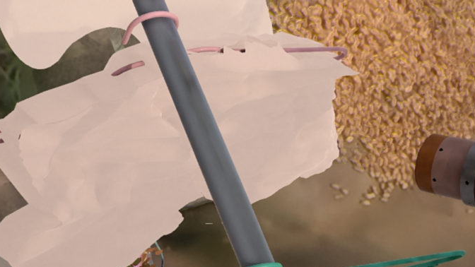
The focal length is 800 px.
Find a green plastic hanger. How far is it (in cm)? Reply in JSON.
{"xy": [452, 256], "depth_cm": 92.5}
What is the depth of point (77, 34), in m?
1.16
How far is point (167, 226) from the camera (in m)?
1.28
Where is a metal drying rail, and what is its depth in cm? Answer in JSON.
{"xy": [252, 253], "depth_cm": 71.9}
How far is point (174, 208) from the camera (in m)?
1.24
